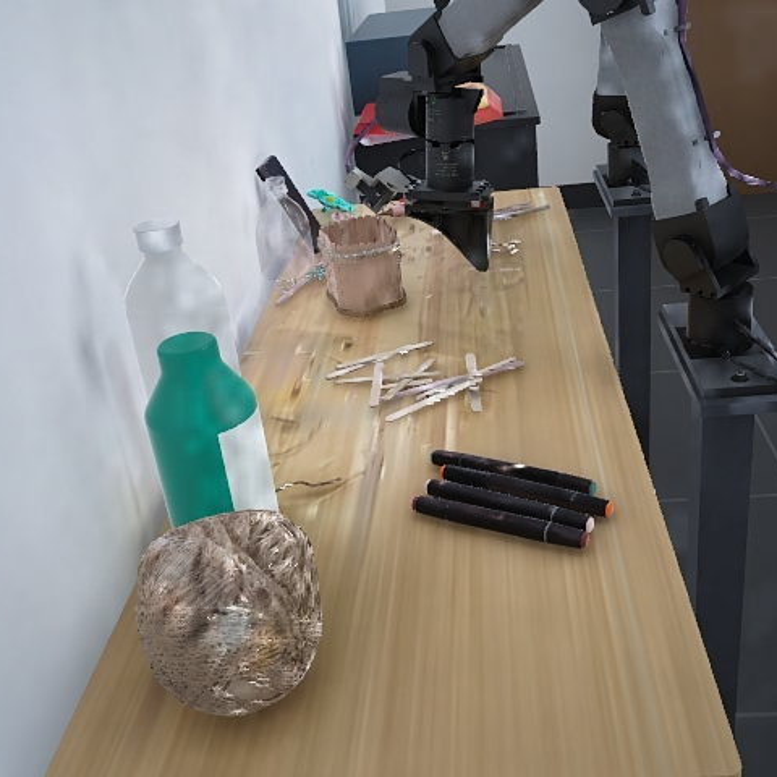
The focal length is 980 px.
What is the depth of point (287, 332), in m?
1.178
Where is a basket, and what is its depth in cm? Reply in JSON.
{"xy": [379, 285], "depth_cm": 118.6}
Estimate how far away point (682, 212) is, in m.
0.931
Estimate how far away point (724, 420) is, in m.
1.005
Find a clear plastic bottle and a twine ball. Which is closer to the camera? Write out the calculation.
Clear plastic bottle: at (280, 224), depth: about 131.9 cm
Twine ball: at (233, 632), depth: about 56.6 cm
Comparison: 56.6 < 131.9
Closer to the camera: twine ball
